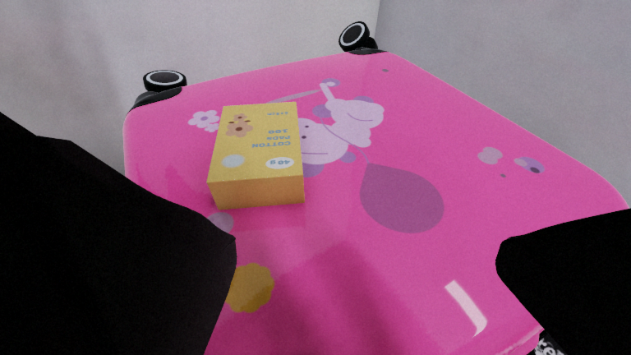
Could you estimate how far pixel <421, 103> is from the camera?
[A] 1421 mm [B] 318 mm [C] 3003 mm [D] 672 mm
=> [B]
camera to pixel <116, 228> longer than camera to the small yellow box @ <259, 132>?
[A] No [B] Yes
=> [A]
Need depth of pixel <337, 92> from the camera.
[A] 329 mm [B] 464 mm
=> [A]
